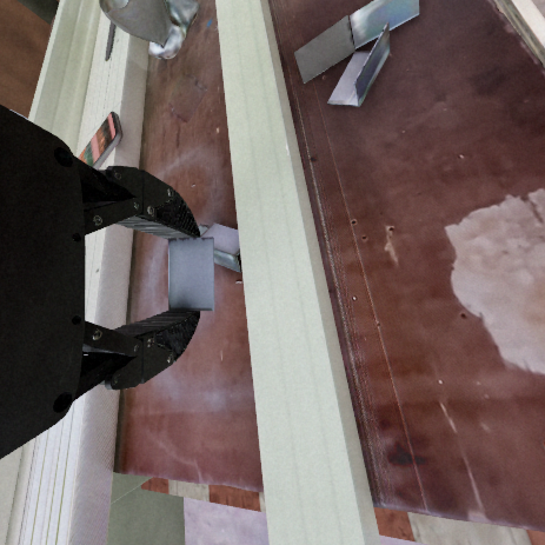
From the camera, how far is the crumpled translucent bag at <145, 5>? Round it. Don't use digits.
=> thirty-three centimetres
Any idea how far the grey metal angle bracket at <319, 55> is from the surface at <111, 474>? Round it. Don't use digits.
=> fifty-five centimetres
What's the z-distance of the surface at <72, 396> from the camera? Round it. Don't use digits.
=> seven centimetres
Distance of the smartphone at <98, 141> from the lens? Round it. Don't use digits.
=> thirty-nine centimetres
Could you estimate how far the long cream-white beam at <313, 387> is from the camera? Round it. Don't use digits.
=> fifteen centimetres
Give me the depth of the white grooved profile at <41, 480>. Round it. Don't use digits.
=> twenty-nine centimetres
